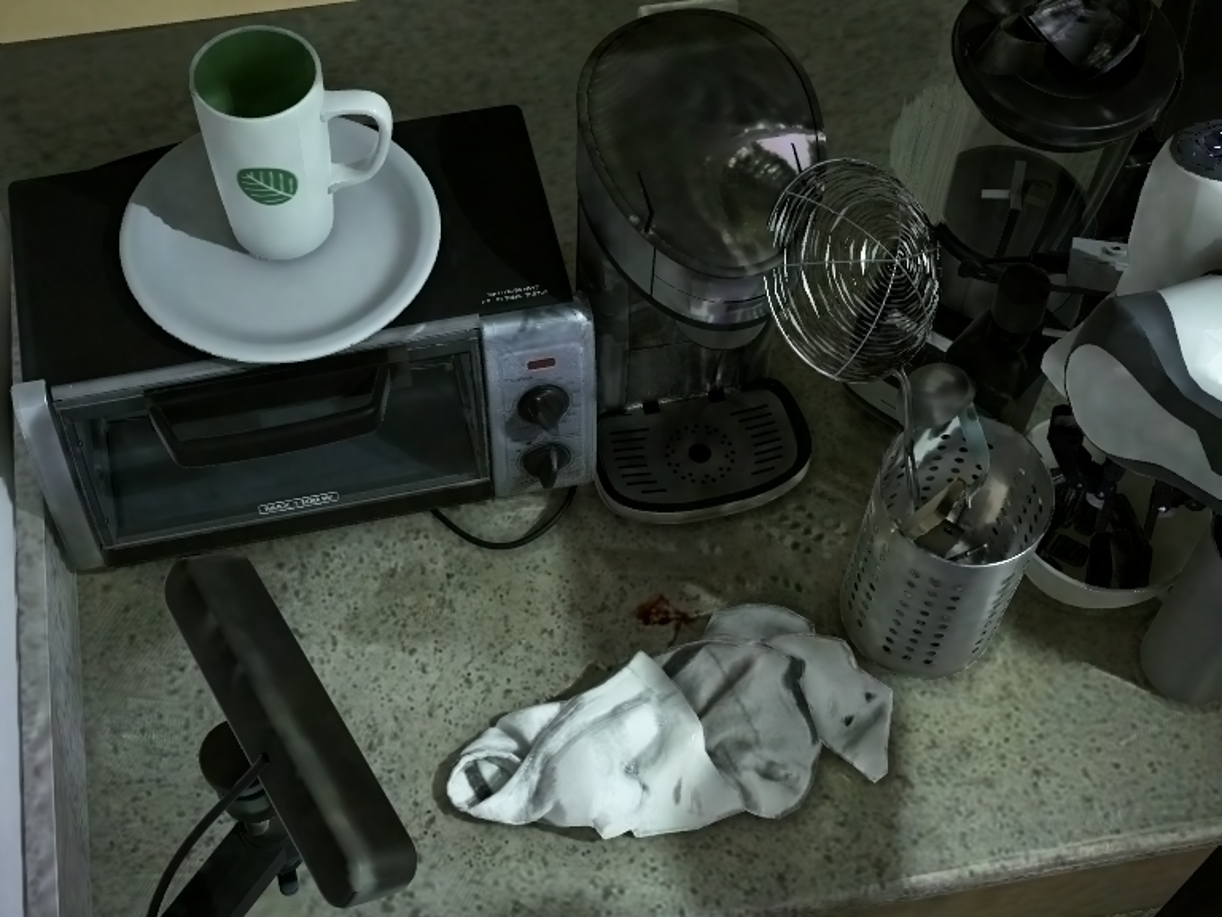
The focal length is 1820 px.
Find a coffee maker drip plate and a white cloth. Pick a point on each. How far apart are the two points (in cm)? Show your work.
Coffee maker drip plate: pixel (654, 446), depth ≈ 142.4 cm
White cloth: pixel (683, 755), depth ≈ 125.8 cm
Difference across the image ≈ 21.5 cm
Depth difference = 142.4 - 125.8 = 16.6 cm
Total distance = √(difference across the image² + depth difference²) = √(21.5² + 16.6²) = 27.2 cm
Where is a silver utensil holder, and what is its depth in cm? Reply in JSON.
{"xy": [895, 647], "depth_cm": 131.5}
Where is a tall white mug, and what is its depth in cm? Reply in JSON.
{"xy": [271, 110], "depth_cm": 123.8}
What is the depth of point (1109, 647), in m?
1.367
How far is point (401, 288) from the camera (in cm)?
123.5
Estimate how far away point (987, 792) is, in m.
1.303
